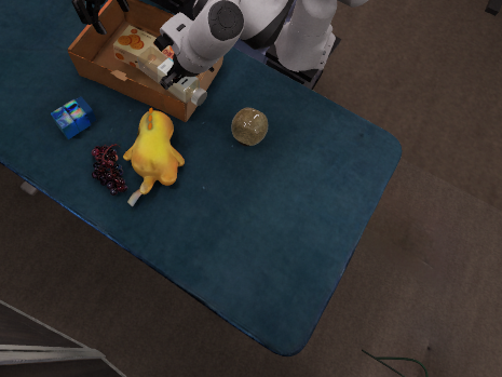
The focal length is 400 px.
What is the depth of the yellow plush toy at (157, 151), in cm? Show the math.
Physical size ≈ 24.6 cm
Edge pixels: (131, 205), (172, 122)
Size in the image = sqrt((172 - 131)^2 + (205 - 122)^2) = 93 px
Distance from the camera = focal length * physical size / size in the image = 400 * 24.6 / 93 = 105.8 cm
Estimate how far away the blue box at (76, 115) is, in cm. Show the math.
Physical size ≈ 9.8 cm
Edge pixels: (58, 127), (89, 107)
Size in the image = sqrt((89 - 58)^2 + (127 - 107)^2) = 37 px
Distance from the camera = focal length * physical size / size in the image = 400 * 9.8 / 37 = 105.9 cm
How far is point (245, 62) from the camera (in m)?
1.273
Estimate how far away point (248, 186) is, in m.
1.091
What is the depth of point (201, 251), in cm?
100.5
